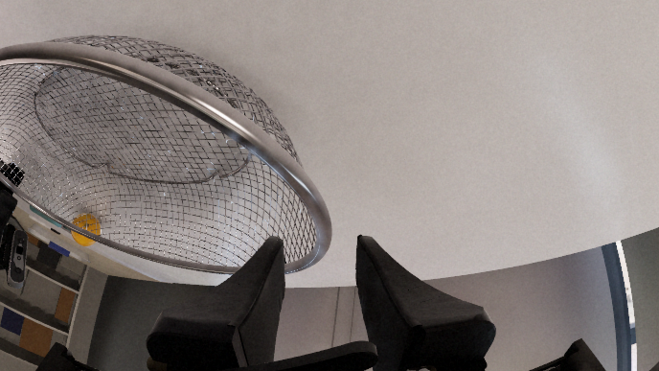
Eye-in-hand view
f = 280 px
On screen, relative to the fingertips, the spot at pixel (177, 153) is higher.
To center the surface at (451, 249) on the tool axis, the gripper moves 15 cm to the right and 10 cm down.
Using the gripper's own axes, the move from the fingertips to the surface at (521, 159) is 13 cm to the right, 3 cm up and 4 cm forward.
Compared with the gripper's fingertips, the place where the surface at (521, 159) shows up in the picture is higher.
